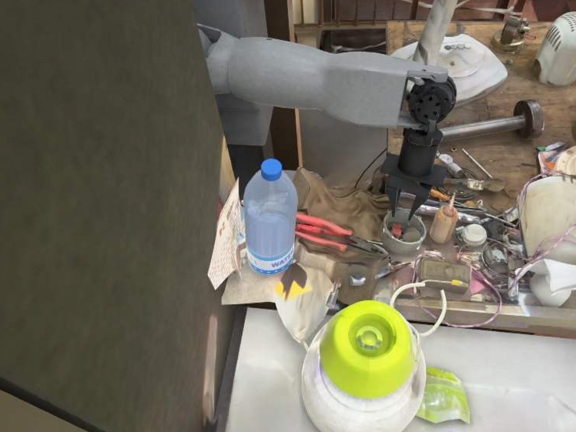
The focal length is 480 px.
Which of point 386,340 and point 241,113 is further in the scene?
point 241,113

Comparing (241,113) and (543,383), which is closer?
(543,383)

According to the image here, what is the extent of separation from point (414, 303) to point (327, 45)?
70.88 inches

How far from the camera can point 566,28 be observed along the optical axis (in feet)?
3.49

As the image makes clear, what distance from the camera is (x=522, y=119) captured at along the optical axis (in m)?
1.03

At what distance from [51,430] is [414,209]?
0.62 metres

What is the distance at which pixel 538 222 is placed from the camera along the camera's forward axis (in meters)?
0.84

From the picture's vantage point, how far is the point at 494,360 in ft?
2.83

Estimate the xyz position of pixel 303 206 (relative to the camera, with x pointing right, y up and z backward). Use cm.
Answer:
(3.2, 1.9, -96.1)

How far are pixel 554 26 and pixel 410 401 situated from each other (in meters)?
0.90

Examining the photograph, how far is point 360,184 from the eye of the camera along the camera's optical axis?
1.98 m

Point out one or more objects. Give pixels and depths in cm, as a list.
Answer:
- clear water bottle (273,243): 77.3 cm
- white cable coil (392,300): 81.2 cm

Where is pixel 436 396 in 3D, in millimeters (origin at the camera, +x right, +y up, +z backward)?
(251, -305, -808)

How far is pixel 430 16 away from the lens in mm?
1057

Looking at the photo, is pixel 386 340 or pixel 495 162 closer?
pixel 386 340

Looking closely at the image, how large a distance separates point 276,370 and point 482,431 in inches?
14.28

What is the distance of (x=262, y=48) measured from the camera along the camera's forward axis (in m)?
0.74

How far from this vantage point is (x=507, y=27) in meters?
1.19
